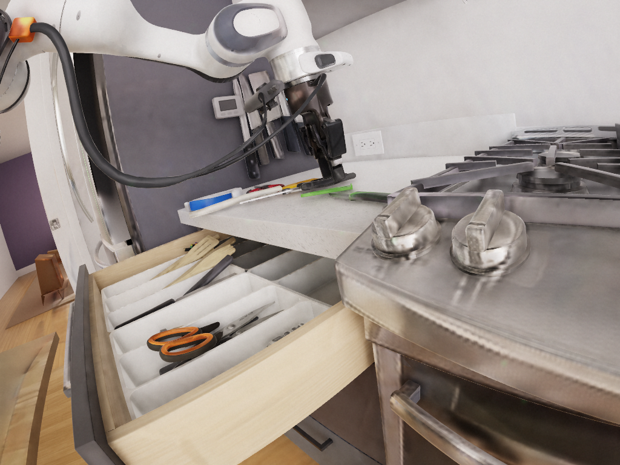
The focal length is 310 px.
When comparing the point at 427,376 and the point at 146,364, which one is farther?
the point at 146,364

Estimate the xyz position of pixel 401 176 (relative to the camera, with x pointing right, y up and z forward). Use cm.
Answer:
(18.4, 11.3, 60.7)

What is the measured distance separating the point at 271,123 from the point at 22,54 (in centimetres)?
76.7

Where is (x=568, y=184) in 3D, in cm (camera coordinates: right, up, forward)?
(27.5, 5.1, 25.1)

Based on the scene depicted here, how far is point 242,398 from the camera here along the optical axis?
0.810 feet

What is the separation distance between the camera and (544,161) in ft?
1.291

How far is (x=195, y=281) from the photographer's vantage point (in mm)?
611

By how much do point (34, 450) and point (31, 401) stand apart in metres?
0.129

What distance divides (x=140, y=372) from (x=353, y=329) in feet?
0.999

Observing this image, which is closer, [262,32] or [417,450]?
[417,450]

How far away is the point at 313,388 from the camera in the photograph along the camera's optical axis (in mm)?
302

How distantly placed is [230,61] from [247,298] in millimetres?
365

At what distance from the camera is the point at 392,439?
352 millimetres

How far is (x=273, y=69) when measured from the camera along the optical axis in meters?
0.459

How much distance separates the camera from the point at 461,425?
0.251 metres

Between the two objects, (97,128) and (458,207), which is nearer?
(458,207)

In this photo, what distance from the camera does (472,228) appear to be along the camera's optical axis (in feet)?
0.552
